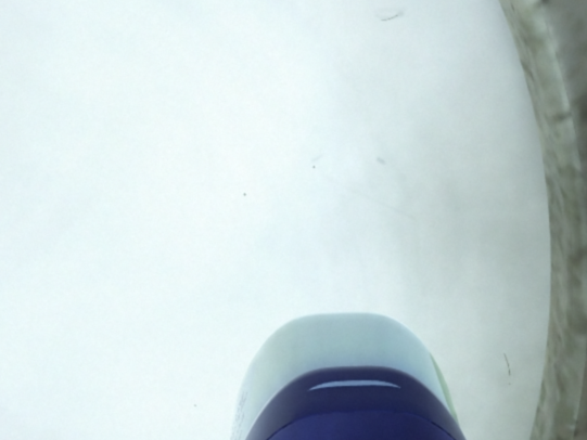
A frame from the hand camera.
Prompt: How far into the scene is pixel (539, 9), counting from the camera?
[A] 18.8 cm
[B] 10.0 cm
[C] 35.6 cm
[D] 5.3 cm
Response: A

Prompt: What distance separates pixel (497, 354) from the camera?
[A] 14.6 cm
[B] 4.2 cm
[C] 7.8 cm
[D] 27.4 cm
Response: D

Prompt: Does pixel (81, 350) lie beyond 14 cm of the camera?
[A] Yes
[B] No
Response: A

